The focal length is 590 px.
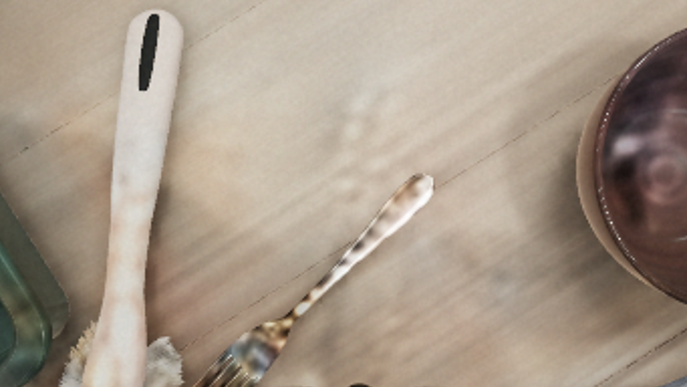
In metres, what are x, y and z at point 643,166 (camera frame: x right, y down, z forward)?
(0.176, -0.016, 0.350)

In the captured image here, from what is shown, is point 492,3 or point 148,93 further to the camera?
point 492,3

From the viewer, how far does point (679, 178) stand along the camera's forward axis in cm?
35.0

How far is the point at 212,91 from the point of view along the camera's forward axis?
35.8cm

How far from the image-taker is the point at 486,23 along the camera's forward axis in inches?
14.13

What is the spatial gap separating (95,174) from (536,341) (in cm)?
28.2

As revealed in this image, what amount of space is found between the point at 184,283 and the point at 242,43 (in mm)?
148

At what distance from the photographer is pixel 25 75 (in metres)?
0.357

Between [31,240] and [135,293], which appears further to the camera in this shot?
[31,240]

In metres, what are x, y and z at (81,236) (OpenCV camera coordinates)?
(-0.157, 0.026, 0.356)

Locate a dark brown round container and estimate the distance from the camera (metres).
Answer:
[663, 158], 0.350 metres

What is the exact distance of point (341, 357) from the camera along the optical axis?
0.355m

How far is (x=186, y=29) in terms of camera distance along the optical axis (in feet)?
1.175

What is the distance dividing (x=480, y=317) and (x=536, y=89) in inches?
5.54

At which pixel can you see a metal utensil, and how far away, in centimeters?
(248,347), 35.3 centimeters

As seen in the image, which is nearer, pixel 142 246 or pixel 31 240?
pixel 142 246

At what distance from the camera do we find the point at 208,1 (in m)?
0.359

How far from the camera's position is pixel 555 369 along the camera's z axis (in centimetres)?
35.6

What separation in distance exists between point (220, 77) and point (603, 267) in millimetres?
256
